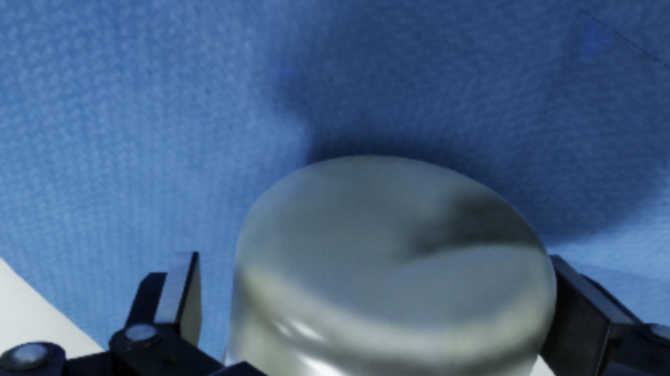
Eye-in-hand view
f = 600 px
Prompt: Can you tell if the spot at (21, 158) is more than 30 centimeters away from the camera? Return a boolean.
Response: false

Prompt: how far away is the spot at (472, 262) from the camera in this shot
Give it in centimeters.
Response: That's 13.6 centimeters.

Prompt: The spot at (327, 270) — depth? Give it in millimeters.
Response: Maybe 129 millimeters.

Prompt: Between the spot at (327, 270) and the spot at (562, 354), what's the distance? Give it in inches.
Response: Straight line: 2.3 inches.

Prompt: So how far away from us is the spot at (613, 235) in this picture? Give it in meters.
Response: It's roughly 0.191 meters from the lens.

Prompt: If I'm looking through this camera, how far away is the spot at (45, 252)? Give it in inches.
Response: Its depth is about 7.4 inches.

